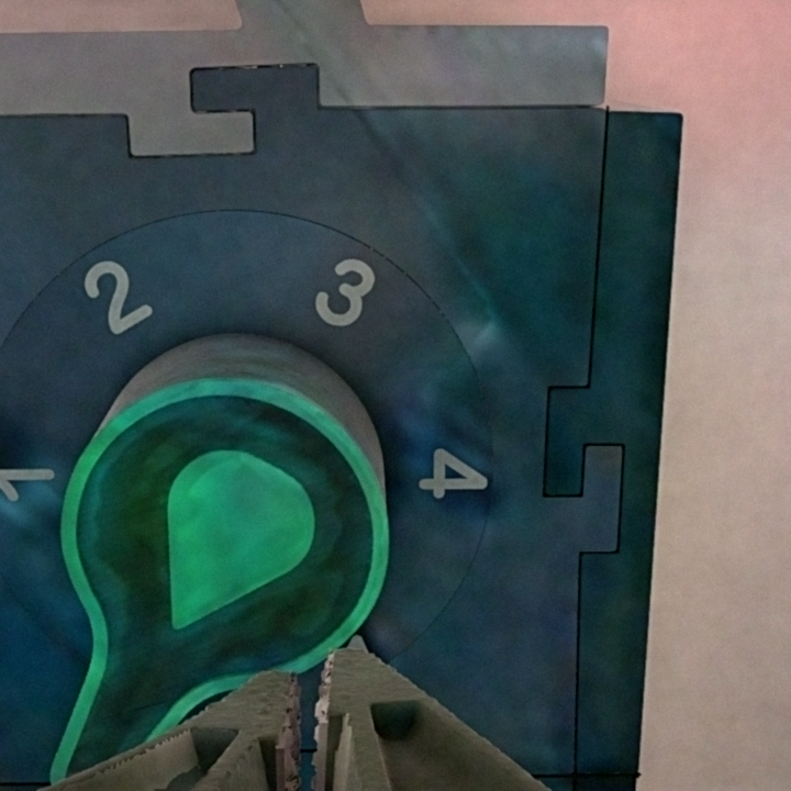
Question: Q: fingertip offset to the spot at pixel (x=103, y=481) in gripper frame? Use cm. Format: JSON Use signs: + is left and up and forward.
Answer: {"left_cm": 2.6, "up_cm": 1.8, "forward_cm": 2.8}

Question: vertical gripper-frame offset to the spot at pixel (x=321, y=265)? Use cm. Format: JSON Count up as positive.
Answer: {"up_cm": 4.1}

Question: Would a 6.6 cm advance of the TCP along its approach vector fall short of the spot at pixel (x=221, y=668)? Format: JSON
Answer: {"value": false}

Question: Can you confirm the spot at pixel (x=221, y=668) lies to the right of the end effector? Format: JSON
Answer: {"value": false}

Question: Camera distance of the spot at pixel (x=321, y=265)? Use cm. Format: JSON
Answer: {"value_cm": 15.0}

